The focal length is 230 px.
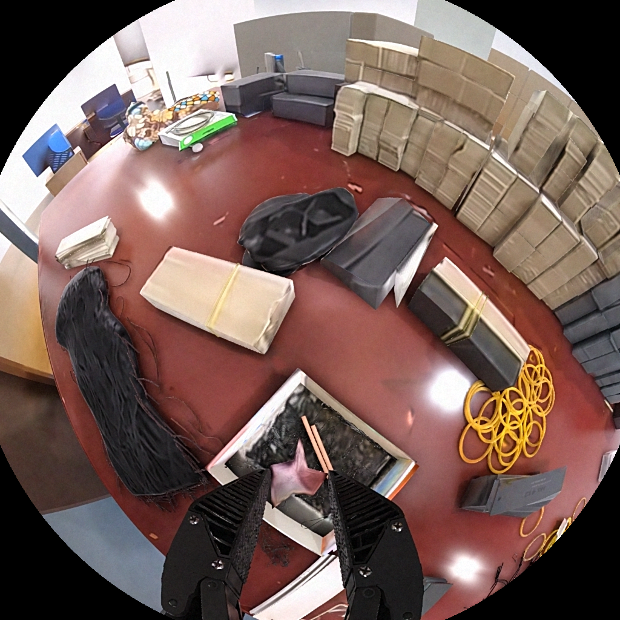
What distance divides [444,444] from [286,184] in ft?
1.080

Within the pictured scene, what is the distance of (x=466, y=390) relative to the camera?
0.558ft

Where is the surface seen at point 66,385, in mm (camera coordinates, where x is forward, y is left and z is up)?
(164, 302, -94)

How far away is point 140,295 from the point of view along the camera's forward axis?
0.682 feet

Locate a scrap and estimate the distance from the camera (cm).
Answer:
(283,476), 11.0 cm

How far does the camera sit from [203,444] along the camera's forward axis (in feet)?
0.512

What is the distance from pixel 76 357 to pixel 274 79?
602 millimetres

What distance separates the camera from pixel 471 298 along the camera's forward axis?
169 millimetres

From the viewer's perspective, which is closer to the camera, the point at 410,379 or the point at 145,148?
the point at 410,379

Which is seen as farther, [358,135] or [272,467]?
[358,135]

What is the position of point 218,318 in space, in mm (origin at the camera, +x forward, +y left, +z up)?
(164, 68, -6)

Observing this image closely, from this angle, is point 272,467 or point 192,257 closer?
point 272,467

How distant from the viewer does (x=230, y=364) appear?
0.182m

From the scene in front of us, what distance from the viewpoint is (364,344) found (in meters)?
0.188

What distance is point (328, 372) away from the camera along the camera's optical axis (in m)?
0.180

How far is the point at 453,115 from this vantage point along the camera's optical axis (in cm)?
16.3

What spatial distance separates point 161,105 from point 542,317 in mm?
939

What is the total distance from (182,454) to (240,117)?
587mm
